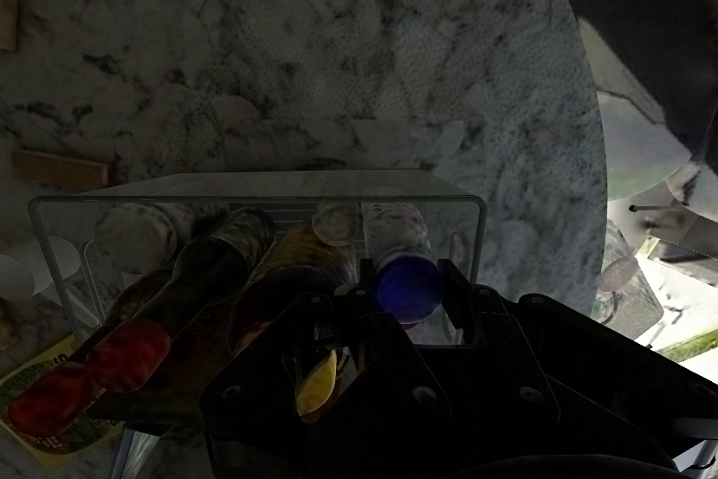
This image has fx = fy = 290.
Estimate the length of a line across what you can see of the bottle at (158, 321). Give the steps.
Actual size ≈ 16.9 cm
Edges: (97, 383), (267, 213)
Apparent size = √((267 - 97)² + (383 - 213)²) = 240 px
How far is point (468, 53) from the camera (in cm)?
24.9
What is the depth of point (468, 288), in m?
0.132
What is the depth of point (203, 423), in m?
0.072
